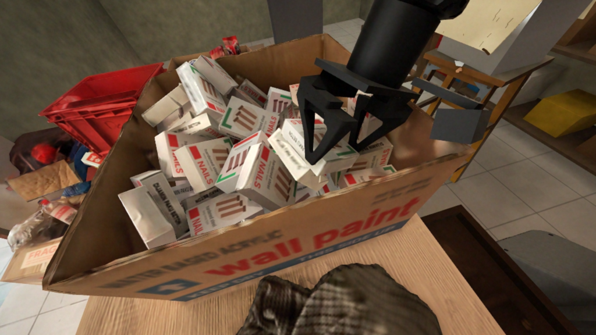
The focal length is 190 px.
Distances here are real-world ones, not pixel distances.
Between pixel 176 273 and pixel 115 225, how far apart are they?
0.328ft

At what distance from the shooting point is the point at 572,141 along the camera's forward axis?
3.976 ft

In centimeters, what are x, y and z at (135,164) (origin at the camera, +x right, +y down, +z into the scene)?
(-24.3, -0.4, 28.0)

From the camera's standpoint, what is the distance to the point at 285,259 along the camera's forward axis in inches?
10.83

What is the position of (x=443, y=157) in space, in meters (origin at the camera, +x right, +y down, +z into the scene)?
(0.139, -0.009, 0.178)

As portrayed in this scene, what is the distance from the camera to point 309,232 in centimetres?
21.5

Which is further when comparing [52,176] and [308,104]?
[52,176]

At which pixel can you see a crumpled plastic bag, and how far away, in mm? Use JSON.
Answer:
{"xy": [20, 235], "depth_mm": 906}

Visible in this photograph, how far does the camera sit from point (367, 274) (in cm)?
29.7

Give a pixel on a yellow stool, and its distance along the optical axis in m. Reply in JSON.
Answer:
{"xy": [478, 77], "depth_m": 0.655}

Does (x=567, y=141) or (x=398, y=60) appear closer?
(x=398, y=60)

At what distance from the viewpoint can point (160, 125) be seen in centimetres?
35.6

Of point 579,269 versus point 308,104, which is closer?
point 308,104

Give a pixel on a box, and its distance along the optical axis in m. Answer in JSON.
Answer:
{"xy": [201, 167], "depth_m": 0.263}

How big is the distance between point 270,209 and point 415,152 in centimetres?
20.9

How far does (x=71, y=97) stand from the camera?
95.0cm

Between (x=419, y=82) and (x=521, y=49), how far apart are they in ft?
2.602

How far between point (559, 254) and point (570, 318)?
0.989 feet

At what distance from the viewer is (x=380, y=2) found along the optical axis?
0.145 metres

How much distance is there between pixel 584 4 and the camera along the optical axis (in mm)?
522
